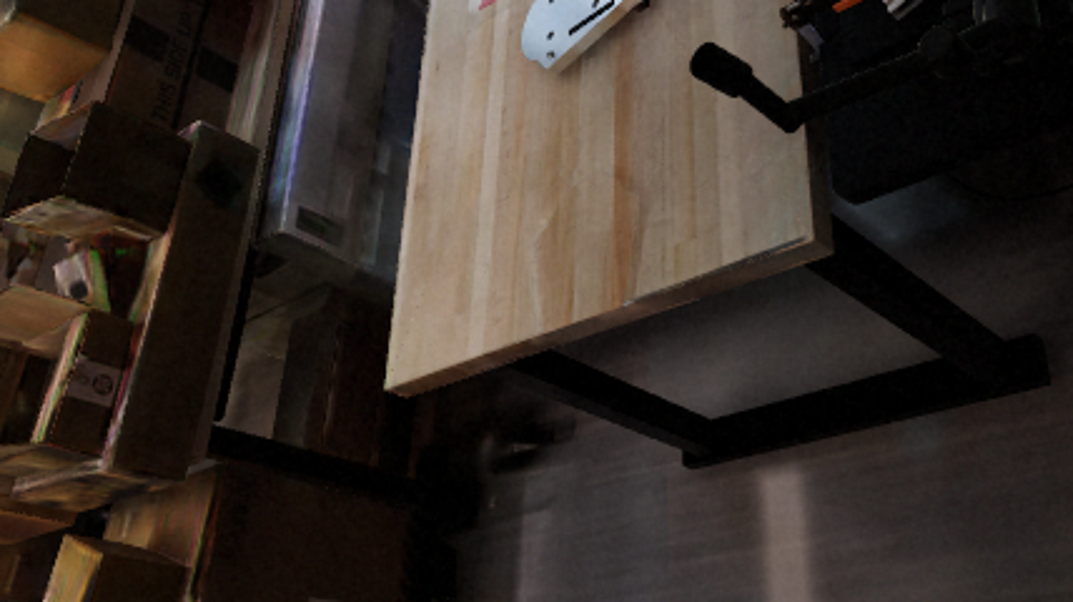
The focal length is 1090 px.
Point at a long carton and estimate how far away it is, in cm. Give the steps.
Location: (214, 214)
Endpoints: (86, 508), (256, 148)
Size in pixels = √((256 - 86)² + (508 - 148)²) = 398 px
Physical size ≈ 77.1 cm
Distance = focal length · physical size / size in pixels = 1090 · 77.1 / 398 = 211.2 cm
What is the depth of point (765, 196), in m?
1.258
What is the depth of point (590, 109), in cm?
154.1
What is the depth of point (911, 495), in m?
1.807
